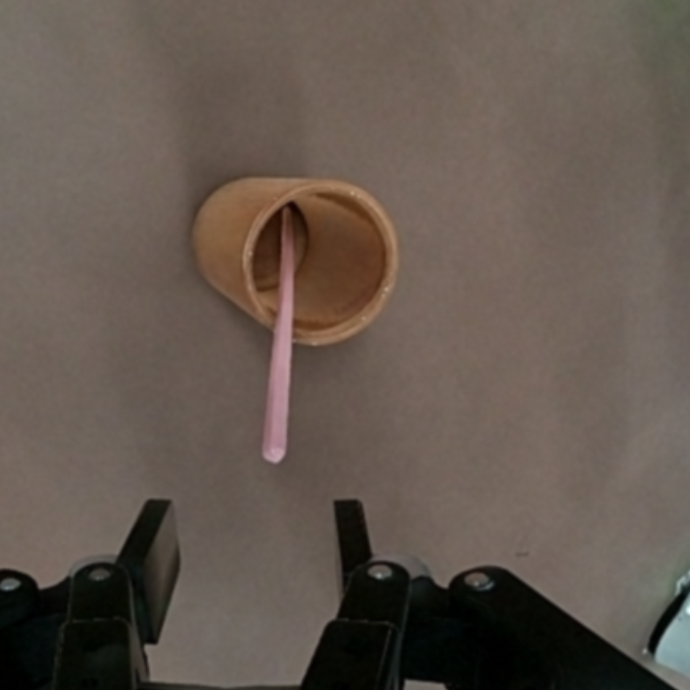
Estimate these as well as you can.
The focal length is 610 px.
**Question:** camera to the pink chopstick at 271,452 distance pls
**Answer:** About 216 mm.

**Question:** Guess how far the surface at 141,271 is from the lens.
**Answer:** About 379 mm.

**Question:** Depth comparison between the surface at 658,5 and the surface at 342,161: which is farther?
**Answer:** The surface at 658,5.

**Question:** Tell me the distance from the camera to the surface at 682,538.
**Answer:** About 774 mm.

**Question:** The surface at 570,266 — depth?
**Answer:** About 532 mm.

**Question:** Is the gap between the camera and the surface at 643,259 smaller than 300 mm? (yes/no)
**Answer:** No.

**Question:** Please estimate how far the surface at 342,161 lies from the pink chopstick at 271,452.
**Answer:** About 263 mm.

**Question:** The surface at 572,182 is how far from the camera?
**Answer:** About 509 mm.

